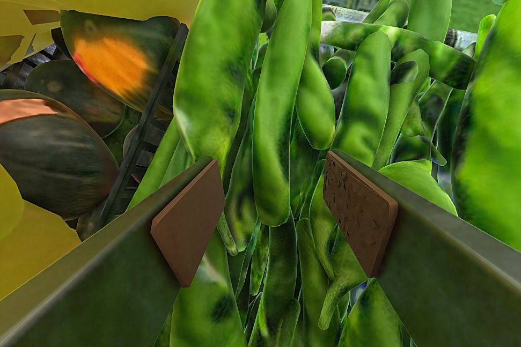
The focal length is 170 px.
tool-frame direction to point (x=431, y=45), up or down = up
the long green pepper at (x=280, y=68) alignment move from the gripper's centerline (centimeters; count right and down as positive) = 0.5, -5.2
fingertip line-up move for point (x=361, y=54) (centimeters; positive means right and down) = 6.3, -6.6
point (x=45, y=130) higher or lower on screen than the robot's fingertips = higher
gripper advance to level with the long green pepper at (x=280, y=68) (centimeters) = 3.5
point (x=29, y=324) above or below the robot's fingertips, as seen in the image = below
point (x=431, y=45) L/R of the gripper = right
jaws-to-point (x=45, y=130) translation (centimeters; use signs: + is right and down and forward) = -18.4, -1.5, 7.1
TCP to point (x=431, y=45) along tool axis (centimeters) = 6.0
